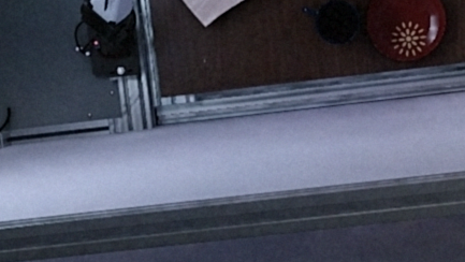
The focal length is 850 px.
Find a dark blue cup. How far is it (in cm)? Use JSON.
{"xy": [340, 14], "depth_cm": 170.2}
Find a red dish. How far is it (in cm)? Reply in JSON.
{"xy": [405, 32], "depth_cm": 170.0}
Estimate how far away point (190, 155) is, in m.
1.245
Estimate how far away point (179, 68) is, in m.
1.725
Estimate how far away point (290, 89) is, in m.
1.768
